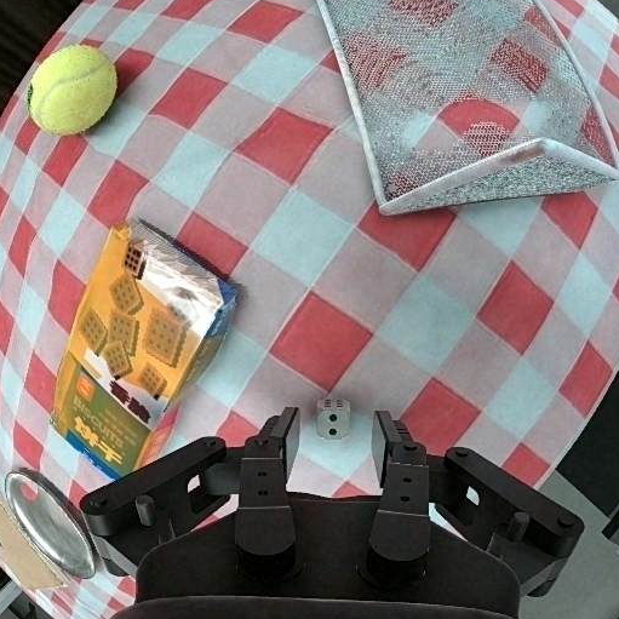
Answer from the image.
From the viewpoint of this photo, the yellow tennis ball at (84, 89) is 13 cm away.
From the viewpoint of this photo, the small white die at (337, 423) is 15 cm away.
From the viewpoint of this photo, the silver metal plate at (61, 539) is 20 cm away.
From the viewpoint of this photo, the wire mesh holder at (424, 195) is 12 cm away.
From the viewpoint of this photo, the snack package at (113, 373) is 16 cm away.
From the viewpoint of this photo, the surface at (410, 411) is 17 cm away.
